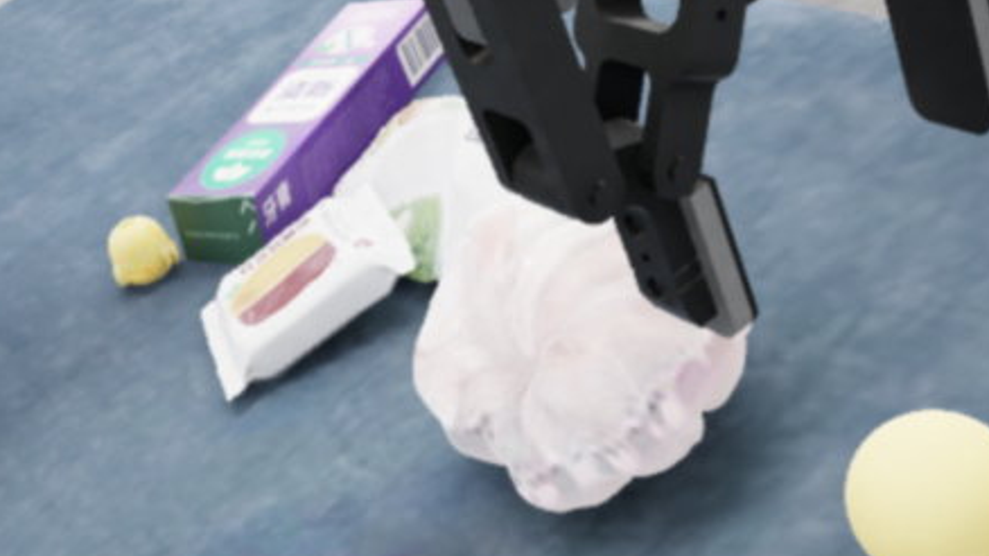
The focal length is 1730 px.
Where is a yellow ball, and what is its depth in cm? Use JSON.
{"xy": [940, 496], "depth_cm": 47.5}
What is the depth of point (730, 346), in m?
0.555
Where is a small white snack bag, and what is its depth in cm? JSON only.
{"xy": [292, 299], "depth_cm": 72.7}
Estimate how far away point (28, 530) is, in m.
0.714
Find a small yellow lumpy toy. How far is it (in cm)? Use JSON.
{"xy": [141, 261], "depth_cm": 83.7}
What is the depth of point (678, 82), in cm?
32.0
